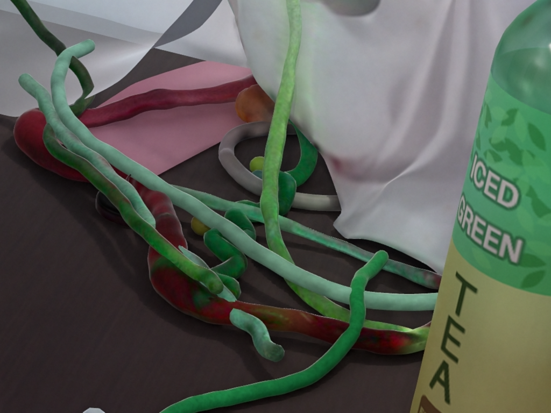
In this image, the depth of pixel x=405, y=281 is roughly 78.3 cm.
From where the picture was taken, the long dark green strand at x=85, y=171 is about 78.8 cm away.
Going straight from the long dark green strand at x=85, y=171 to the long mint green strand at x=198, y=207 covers 5.3 cm.
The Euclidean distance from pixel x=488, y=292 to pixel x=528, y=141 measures 5.8 cm.
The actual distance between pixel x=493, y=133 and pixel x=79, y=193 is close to 25.9 cm.
